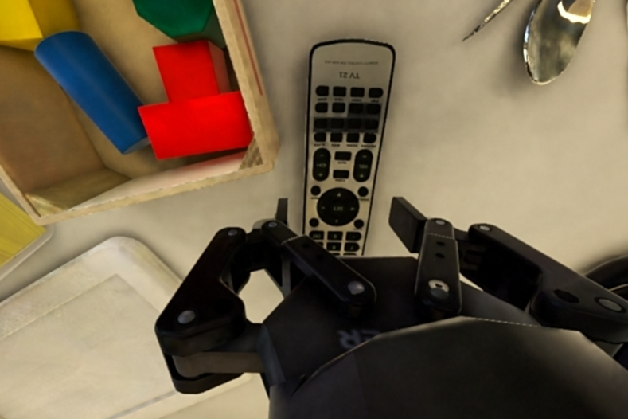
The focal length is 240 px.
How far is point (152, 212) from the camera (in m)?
0.194
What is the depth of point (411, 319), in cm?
6.9
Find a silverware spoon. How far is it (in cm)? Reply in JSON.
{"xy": [544, 54], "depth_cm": 14.7}
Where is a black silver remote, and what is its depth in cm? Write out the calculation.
Position in the image: (355, 137)
Edge pixels: (305, 140), (380, 151)
Size in the image = √((380 - 305)² + (151 - 140)²) = 76 px
Actual size ≈ 4.9 cm
Distance from the camera = focal length · actual size / size in the image = 240 · 4.9 / 76 = 15.5 cm
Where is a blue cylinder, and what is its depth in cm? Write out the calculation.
Position in the image: (71, 56)
Edge pixels: (79, 106), (118, 71)
Size in the image = √((118 - 79)² + (106 - 71)²) = 52 px
Actual size ≈ 2.9 cm
Distance from the camera = focal length · actual size / size in the image = 240 · 2.9 / 52 = 13.4 cm
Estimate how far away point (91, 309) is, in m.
0.222
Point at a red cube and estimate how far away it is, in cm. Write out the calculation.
Position in the image: (185, 70)
Edge pixels: (160, 75), (226, 64)
Size in the image = √((226 - 160)² + (75 - 64)²) = 67 px
Actual size ≈ 3.8 cm
Distance from the camera = focal length · actual size / size in the image = 240 · 3.8 / 67 = 13.6 cm
